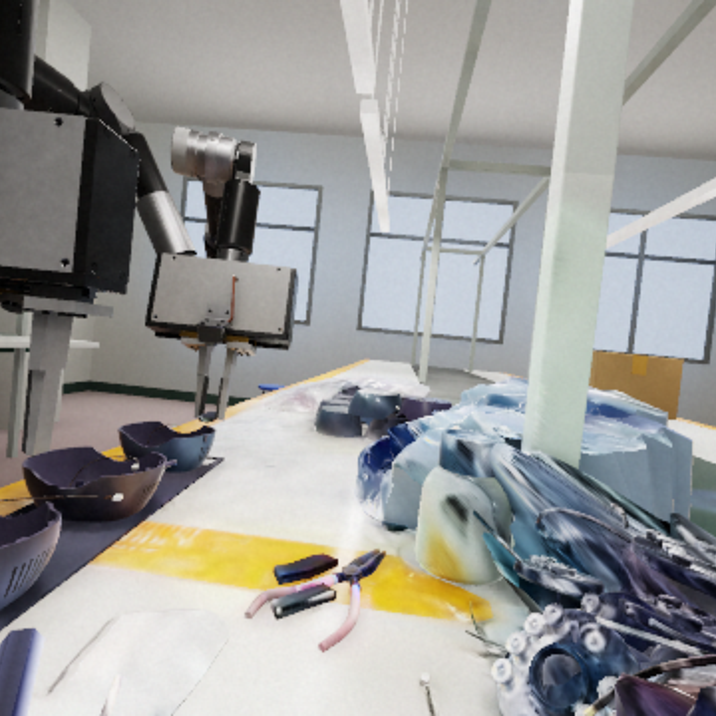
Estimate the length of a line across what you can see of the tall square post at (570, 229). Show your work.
True size ≈ 4.2 cm
Endpoints: (545, 227), (606, 234)
Size in pixels = sqrt((606 - 545)^2 + (234 - 227)^2) = 61 px
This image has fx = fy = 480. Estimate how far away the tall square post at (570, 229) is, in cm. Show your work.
Distance = focal length * true size / size in pixels = 480 * 4.2 / 61 = 33.0 cm
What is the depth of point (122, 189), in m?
0.262
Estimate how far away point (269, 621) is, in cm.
27.4
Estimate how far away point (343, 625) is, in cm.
26.9
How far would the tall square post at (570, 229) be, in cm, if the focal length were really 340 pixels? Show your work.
Distance = focal length * true size / size in pixels = 340 * 4.2 / 61 = 23.4 cm
